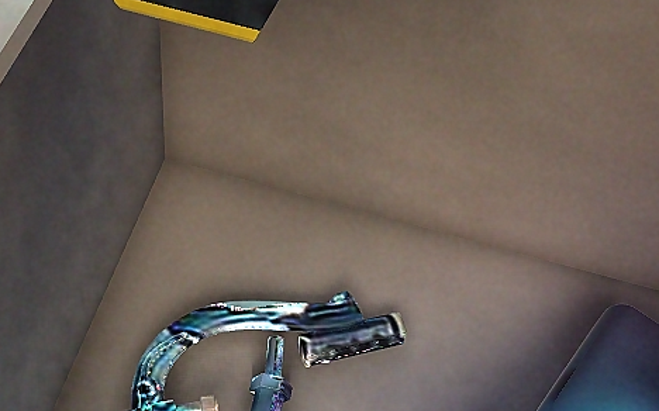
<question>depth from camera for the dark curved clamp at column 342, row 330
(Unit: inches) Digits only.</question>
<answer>16.3</answer>
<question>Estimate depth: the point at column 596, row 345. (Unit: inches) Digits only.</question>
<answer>15.2</answer>
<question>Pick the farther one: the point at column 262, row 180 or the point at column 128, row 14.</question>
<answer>point at column 262, row 180</answer>
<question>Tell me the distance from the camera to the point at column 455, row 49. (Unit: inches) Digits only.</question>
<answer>14.5</answer>
